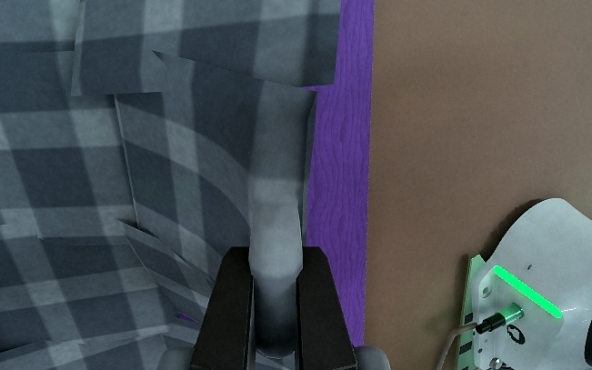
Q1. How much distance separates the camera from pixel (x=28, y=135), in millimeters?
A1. About 174 millimeters.

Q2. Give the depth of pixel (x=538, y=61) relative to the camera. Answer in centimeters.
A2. About 46.3 centimeters.

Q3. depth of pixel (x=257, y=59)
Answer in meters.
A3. About 0.126 meters.

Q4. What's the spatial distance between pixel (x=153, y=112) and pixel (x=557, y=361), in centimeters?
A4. About 50.9 centimeters.

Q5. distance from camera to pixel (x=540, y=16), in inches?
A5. About 17.4 inches.

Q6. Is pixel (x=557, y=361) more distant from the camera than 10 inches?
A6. Yes.

